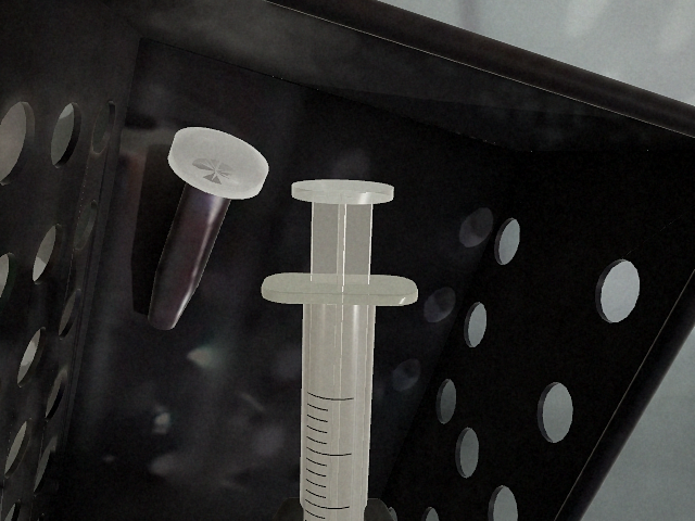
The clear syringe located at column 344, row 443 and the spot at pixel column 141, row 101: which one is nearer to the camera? the clear syringe located at column 344, row 443
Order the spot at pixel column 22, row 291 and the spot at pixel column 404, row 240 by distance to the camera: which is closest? the spot at pixel column 22, row 291
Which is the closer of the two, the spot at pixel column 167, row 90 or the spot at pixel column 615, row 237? the spot at pixel column 615, row 237
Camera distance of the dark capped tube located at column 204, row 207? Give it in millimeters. 163 mm
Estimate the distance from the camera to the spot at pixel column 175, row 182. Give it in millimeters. 177 mm
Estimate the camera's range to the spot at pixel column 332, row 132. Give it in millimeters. 173 mm
